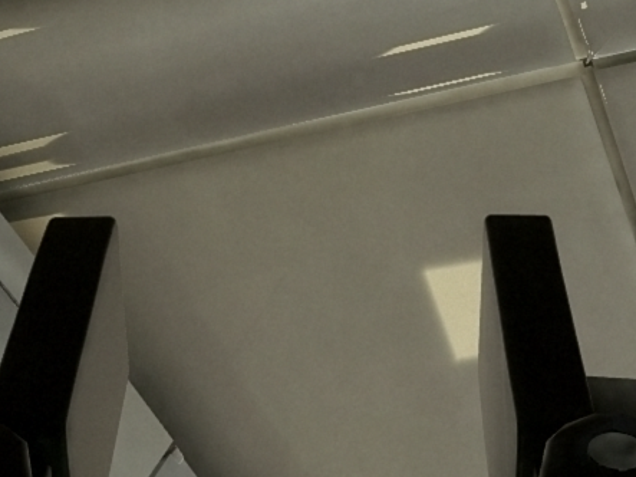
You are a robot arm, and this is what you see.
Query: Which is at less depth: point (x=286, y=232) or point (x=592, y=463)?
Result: point (x=592, y=463)
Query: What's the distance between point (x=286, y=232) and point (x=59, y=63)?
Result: about 6.2 centimetres
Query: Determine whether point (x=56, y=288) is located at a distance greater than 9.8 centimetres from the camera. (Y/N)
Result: Y
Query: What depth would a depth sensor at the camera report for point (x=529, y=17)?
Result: about 32.1 centimetres
